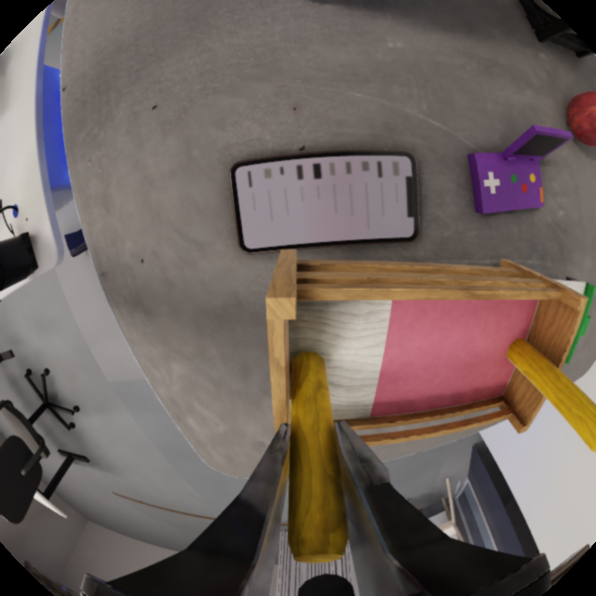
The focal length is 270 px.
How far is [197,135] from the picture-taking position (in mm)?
188

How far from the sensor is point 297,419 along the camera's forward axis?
0.09 meters

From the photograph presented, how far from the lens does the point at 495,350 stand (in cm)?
13.9

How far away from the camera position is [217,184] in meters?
0.20

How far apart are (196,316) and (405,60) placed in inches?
12.49

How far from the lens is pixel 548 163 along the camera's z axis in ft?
0.57

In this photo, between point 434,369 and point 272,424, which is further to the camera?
point 272,424

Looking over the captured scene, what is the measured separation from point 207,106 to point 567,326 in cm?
31.1

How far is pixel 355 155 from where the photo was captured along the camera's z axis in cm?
18.5

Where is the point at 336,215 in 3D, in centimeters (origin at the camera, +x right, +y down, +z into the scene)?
(3.1, -6.6, 20.4)

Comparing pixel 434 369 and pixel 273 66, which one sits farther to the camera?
pixel 273 66

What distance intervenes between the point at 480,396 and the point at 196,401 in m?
0.30

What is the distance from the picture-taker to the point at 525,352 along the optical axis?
123mm

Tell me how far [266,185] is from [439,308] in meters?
0.15

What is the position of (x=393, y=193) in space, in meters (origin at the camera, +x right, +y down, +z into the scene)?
(0.078, -0.085, 0.195)

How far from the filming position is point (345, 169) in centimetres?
19.0

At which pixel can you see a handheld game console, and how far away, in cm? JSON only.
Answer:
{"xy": [514, 175], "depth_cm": 17.4}

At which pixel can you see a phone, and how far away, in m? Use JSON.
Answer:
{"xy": [264, 194], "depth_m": 0.199}

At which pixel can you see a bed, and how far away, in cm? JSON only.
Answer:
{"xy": [490, 356], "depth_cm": 14.0}

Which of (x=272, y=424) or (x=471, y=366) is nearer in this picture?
(x=471, y=366)
